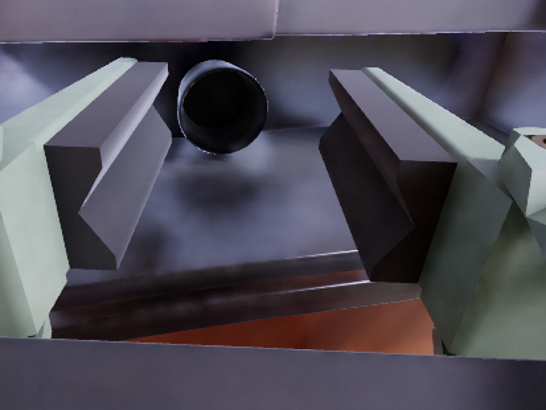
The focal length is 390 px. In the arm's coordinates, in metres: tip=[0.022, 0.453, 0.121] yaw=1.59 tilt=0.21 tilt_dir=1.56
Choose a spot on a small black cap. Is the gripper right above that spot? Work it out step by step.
Small black cap: at (222, 111)
Where the gripper would land: (224, 70)
Offset right in the picture ≈ 0.000 m
Offset up in the picture ≈ -0.015 m
Picture right, in the arm's axes = (cos(yaw), sin(yaw)) = (cos(1.59), sin(1.59)) = (-0.019, 1.000)
Picture up, in the arm's axes = (-sin(yaw), cos(yaw)) = (-1.000, -0.019)
Move = offset right * picture right + offset up * picture up = 0.000 * (-0.019, 1.000) + (-0.015) * (-1.000, -0.019) = (0.015, 0.000) m
New position = tip + move = (0.022, 0.453) + (0.015, 0.000) = (0.037, 0.453) m
Distance to move = sqrt(0.015^2 + 0.000^2) = 0.015 m
Lined up (within 0.02 m)? 0.015 < 0.02, so yes
